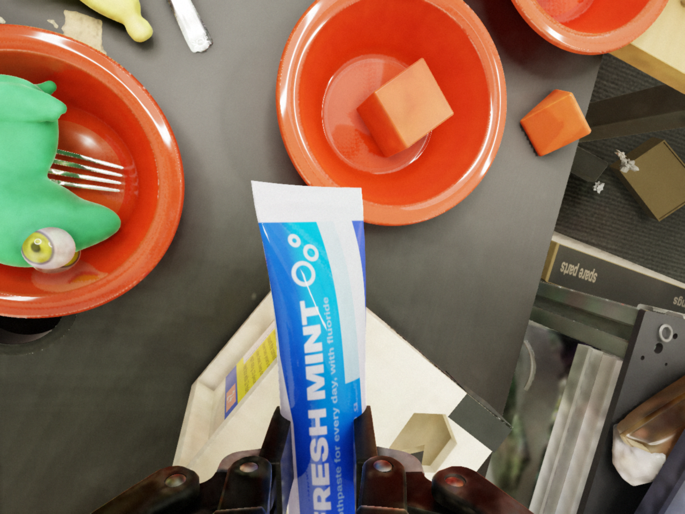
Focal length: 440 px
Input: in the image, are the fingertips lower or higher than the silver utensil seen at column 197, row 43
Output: lower
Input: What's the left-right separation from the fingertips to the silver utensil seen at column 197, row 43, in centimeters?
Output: 10.0 cm to the left
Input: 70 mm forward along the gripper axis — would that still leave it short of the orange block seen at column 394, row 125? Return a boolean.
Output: true
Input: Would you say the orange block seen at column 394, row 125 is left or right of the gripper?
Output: right
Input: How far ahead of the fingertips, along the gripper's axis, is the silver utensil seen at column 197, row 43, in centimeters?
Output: ~18.2 cm
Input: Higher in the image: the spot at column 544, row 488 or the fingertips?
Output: the fingertips
